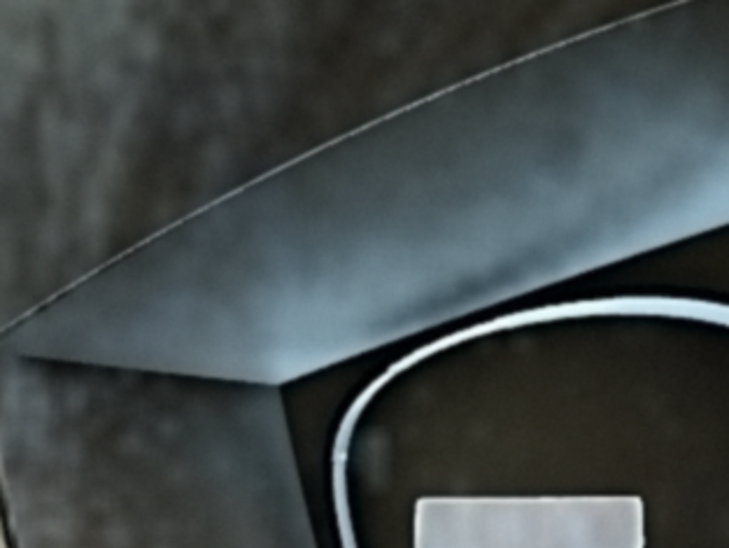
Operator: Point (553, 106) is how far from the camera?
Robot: 4.6 inches
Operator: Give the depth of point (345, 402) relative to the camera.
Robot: 8.5 inches
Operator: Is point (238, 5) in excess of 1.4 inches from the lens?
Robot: yes
